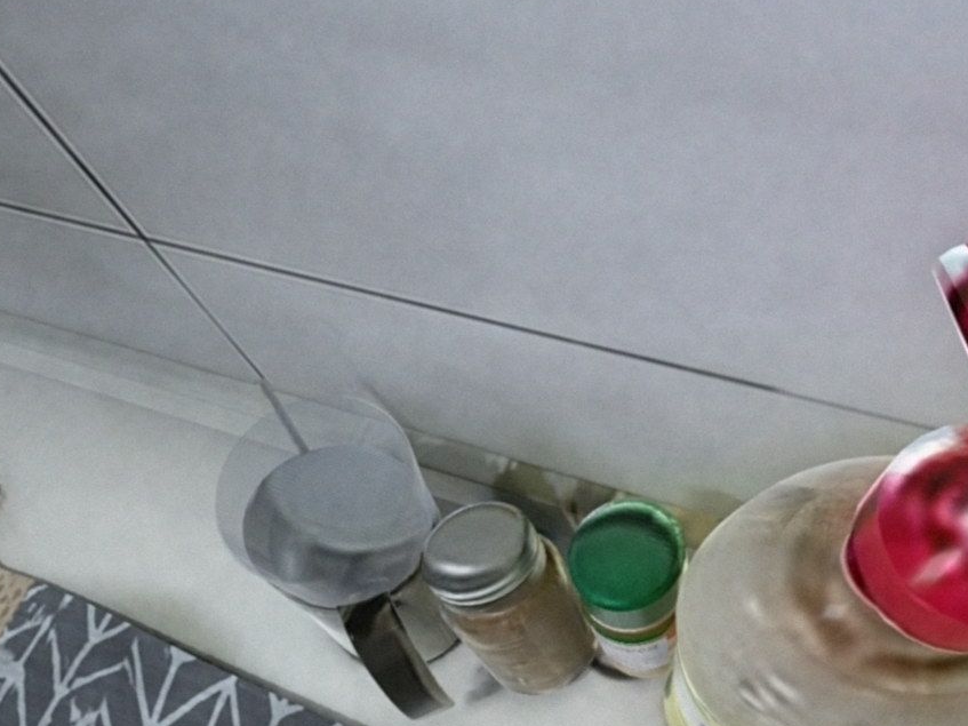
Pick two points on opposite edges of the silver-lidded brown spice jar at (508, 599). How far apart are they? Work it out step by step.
Physical size ≈ 5.0 cm
Opposite edges: (461, 639), (560, 556)
Size in the image = sqrt((560 - 461)^2 + (639 - 556)^2) = 129 px
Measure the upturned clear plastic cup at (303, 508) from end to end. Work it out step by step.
Physical size ≈ 7.1 cm
Opposite edges: (219, 537), (420, 470)
Size in the image = sqrt((420 - 219)^2 + (537 - 470)^2) = 212 px
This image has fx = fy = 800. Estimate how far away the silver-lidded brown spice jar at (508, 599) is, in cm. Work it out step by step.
Distance = focal length * physical size / size in the image = 800 * 5.0 / 129 = 31.0 cm
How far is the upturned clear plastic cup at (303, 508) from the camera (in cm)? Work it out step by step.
Distance = focal length * physical size / size in the image = 800 * 7.1 / 212 = 26.8 cm
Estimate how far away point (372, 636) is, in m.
0.284
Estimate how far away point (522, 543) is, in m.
0.286
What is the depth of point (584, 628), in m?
0.340
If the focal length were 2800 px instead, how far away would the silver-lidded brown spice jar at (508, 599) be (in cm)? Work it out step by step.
Distance = focal length * physical size / size in the image = 2800 * 5.0 / 129 = 108.5 cm
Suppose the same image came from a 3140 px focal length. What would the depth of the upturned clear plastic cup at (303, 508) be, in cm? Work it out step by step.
Distance = focal length * physical size / size in the image = 3140 * 7.1 / 212 = 105.2 cm
